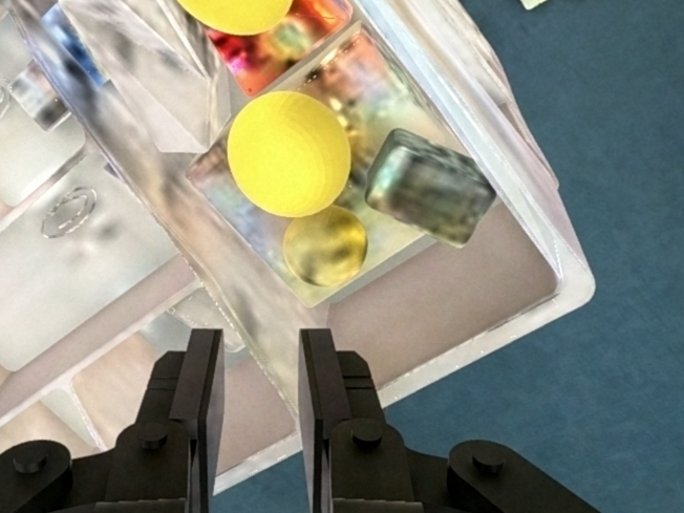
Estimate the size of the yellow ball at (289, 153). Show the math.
Physical span ≈ 3.2 cm
Edge pixels: (289, 91), (289, 217)
Span in the image = 217 - 91 = 126 px
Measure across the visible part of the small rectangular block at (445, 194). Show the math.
Physical span ≈ 3.2 cm
Edge pixels: (374, 160), (485, 214)
Span in the image = √((485 - 374)² + (214 - 160)²) = 123 px
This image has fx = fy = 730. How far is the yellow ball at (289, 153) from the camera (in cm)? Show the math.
Depth = focal length · physical span / span in the image = 730 · 3.2 / 126 = 18.5 cm
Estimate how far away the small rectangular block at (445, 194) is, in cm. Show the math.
Depth = focal length · physical span / span in the image = 730 · 3.2 / 123 = 19.0 cm
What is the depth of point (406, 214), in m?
0.191
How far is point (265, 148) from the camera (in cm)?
17.9
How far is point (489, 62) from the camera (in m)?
0.306
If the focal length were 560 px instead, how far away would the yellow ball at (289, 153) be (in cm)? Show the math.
Depth = focal length · physical span / span in the image = 560 · 3.2 / 126 = 14.2 cm
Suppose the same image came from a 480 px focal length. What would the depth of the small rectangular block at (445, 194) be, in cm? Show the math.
Depth = focal length · physical span / span in the image = 480 · 3.2 / 123 = 12.5 cm
